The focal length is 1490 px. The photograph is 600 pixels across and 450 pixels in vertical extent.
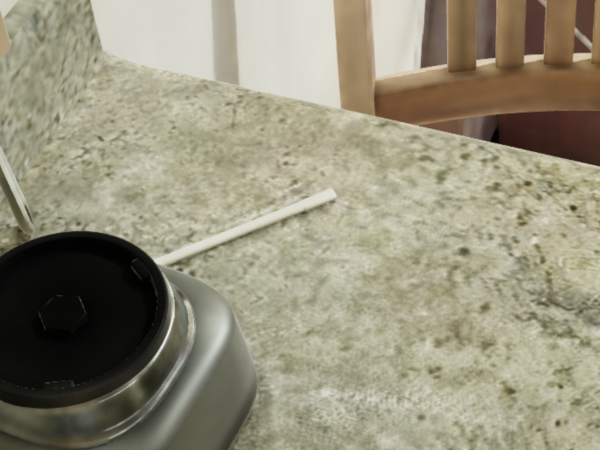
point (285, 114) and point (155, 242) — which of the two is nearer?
point (155, 242)

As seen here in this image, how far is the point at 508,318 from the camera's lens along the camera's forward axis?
3.108 feet

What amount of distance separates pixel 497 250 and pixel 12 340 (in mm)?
335

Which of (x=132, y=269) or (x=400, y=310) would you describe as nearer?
(x=132, y=269)

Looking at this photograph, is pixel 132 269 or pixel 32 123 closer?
pixel 132 269

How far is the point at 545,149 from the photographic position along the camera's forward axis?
7.218ft

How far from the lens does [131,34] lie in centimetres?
122.0

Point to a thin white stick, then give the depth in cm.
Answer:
(277, 217), 101.8 cm

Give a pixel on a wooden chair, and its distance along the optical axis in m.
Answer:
(578, 90), 1.459 m

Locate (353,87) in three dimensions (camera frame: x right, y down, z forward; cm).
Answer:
(5.1, -13.2, 142.6)

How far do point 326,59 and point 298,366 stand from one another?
795 millimetres

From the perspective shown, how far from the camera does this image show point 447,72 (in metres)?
1.457

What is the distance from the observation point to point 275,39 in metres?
1.521

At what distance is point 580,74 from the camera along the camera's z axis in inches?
56.90

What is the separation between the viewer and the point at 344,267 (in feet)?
3.242

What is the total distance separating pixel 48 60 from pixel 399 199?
271 millimetres

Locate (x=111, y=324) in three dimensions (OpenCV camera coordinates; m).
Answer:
(-0.106, 0.056, 0.830)

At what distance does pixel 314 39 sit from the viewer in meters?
1.630

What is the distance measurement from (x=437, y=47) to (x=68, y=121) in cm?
99.2
